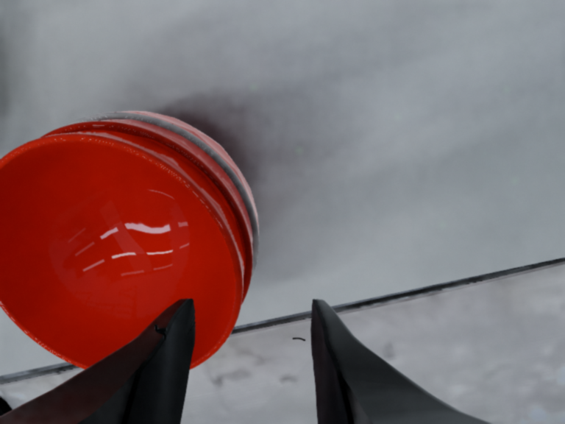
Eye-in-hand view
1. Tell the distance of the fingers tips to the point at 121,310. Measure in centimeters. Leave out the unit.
12.1
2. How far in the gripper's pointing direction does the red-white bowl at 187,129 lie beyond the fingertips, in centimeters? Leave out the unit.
8.3
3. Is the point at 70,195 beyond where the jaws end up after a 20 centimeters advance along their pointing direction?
nope
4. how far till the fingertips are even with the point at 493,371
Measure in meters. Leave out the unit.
0.050
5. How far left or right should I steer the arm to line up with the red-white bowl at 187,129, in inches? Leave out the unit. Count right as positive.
-1.1
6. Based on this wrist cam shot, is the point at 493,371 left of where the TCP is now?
nope
